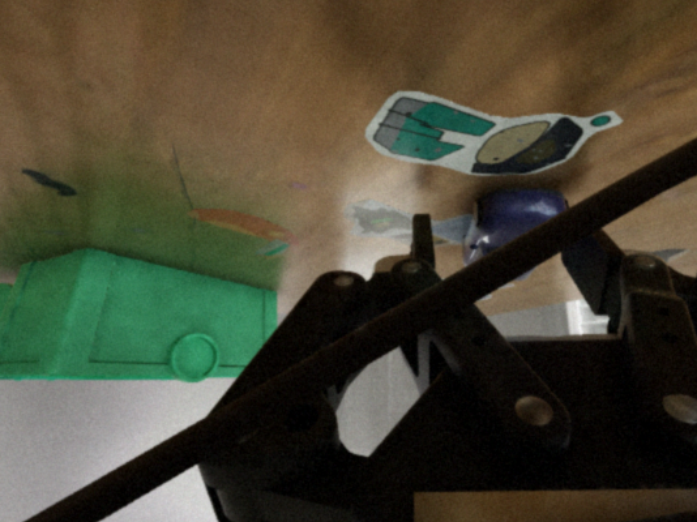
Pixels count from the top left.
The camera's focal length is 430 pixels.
how do i move the hand so it points straight at the green box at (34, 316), left/right and up/down
(Unit: mm)
221mm to the left, then 60mm down.
Should the TCP slide left or right to align with the spot at (222, 366)?
Left.
Relative to the TCP, is the spot at (227, 324) off to the right? Write 1 for yes and 0 for no.
0
Do I correct left or right to get aligned with the spot at (524, 291)?
Right.
How far does the arm still need to advance before the fingertips are even with the green box? (Unit: mm)
26mm.
